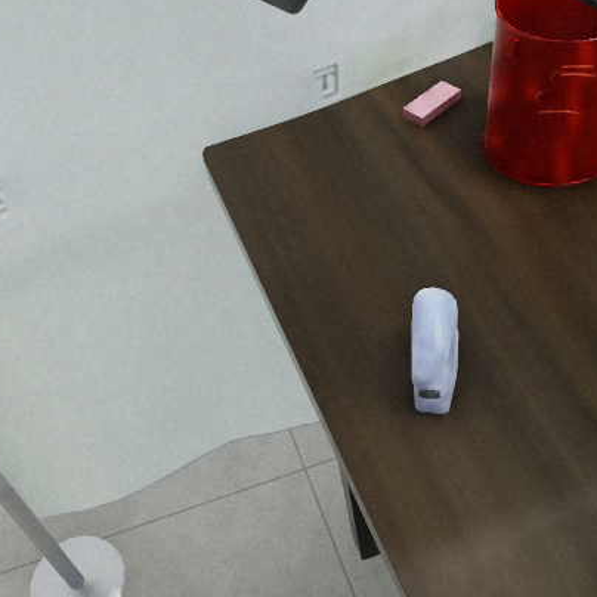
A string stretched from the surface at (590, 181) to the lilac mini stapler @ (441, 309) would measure 18.6 centimeters.
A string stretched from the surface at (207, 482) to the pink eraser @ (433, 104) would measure 83.2 centimeters.
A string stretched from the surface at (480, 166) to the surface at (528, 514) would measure 28.3 centimeters.
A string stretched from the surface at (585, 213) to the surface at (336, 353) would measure 20.3 centimeters.
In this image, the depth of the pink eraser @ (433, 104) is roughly 70.5 centimeters.
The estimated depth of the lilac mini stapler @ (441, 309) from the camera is 53.0 centimeters.
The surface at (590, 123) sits 59.8 centimeters from the camera.
